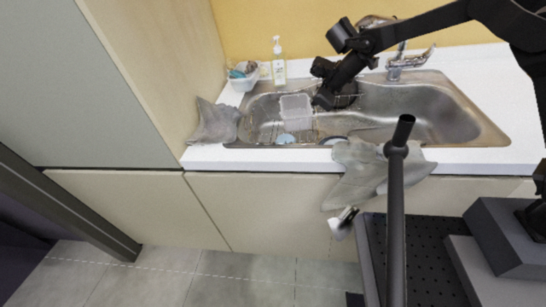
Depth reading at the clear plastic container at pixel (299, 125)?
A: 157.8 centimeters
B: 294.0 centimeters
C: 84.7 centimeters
C
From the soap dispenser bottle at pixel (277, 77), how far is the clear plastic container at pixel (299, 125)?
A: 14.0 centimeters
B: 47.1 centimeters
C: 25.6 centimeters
C
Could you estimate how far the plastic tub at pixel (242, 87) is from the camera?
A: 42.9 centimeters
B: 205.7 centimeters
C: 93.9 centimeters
C
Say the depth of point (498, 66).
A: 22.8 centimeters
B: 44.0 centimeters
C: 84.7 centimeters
C
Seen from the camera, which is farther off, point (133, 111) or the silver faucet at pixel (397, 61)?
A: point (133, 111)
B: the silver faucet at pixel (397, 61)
B
